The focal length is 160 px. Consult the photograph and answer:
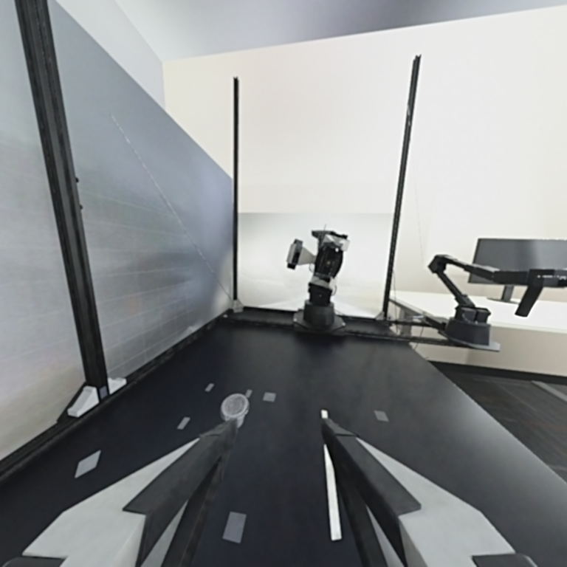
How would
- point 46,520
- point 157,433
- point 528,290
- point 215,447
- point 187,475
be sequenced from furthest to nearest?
point 528,290
point 157,433
point 46,520
point 215,447
point 187,475

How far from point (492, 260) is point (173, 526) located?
2.00 meters

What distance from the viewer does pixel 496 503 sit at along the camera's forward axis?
0.20 meters

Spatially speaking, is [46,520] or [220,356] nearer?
[46,520]

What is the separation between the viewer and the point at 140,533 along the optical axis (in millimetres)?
46

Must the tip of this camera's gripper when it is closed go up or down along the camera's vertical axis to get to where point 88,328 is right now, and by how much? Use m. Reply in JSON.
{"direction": "up", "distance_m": 0.024}

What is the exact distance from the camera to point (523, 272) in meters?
0.42

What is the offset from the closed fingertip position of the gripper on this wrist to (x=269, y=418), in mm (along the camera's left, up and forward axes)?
(23, -148, 183)

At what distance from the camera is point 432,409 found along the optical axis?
0.33 meters

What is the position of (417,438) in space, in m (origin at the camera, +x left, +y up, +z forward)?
(-0.225, -0.261, 0.276)

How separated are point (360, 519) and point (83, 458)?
0.39 meters

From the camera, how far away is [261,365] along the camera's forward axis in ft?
1.46

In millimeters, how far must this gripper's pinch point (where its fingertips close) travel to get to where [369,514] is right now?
60

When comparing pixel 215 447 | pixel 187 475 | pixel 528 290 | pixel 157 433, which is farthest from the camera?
pixel 528 290

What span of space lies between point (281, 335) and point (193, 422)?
0.36 m

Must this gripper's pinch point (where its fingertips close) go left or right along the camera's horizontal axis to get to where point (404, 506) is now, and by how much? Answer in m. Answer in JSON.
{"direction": "right", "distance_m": 0.040}

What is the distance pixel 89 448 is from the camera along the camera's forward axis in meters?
0.24

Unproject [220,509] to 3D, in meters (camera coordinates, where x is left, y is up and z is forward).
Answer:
(0.074, -0.264, 0.192)

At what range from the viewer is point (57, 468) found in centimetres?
22.2

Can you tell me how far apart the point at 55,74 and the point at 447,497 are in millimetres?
533

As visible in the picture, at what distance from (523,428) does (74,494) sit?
6.899 ft

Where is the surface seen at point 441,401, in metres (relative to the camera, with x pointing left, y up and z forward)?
(-0.339, -0.252, 0.352)

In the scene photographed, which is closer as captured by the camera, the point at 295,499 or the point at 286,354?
the point at 295,499

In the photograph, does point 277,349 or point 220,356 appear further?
point 277,349

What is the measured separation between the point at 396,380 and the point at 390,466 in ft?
1.46

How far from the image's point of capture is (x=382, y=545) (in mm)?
65

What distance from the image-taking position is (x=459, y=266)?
62.0 cm
